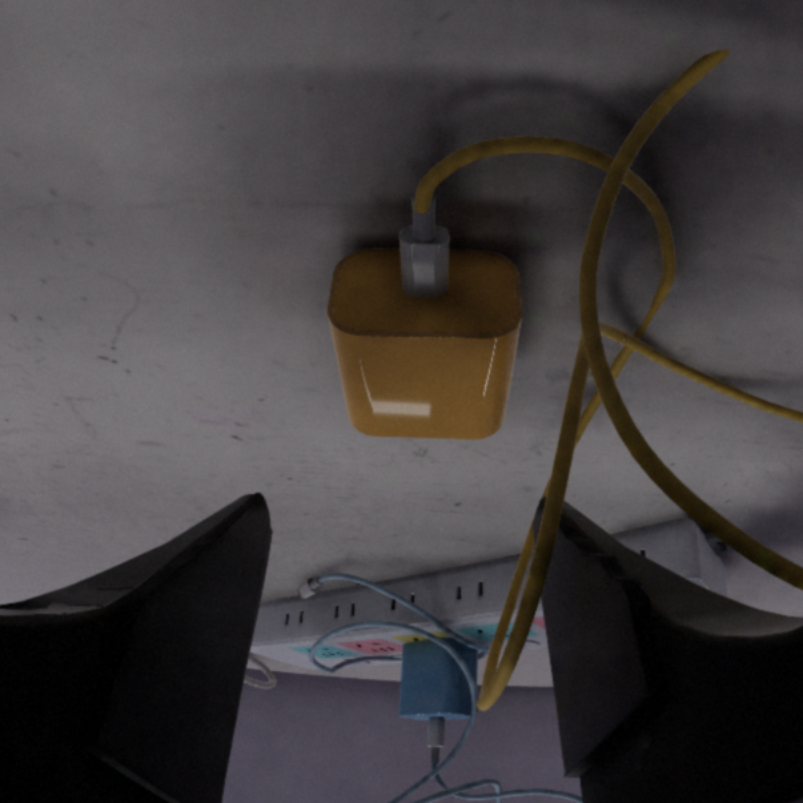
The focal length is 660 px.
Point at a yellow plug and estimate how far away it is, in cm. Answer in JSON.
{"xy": [444, 312], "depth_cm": 13.9}
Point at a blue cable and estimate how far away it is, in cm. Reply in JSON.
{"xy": [466, 797], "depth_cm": 30.1}
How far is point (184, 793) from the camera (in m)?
0.10
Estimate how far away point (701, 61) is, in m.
0.10
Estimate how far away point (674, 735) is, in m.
0.07
